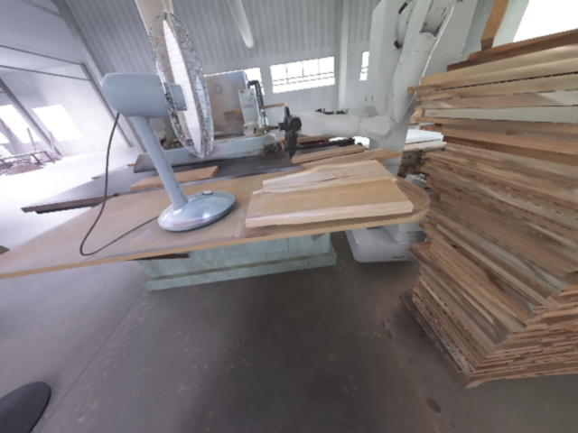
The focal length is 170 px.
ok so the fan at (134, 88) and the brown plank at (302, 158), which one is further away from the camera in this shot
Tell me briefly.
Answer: Looks like the brown plank.
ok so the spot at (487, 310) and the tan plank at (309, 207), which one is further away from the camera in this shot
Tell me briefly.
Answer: Looks like the spot at (487, 310).
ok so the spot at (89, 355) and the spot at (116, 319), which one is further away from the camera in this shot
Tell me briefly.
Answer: Looks like the spot at (116, 319).
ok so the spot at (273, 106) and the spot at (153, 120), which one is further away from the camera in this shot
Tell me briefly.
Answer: Looks like the spot at (273, 106).
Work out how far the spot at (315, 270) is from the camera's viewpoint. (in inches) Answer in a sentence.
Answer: It's about 57.6 inches away.
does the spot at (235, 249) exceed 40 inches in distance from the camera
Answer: Yes
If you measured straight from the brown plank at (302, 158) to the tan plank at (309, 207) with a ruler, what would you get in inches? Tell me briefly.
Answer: Around 24.2 inches, point to point.
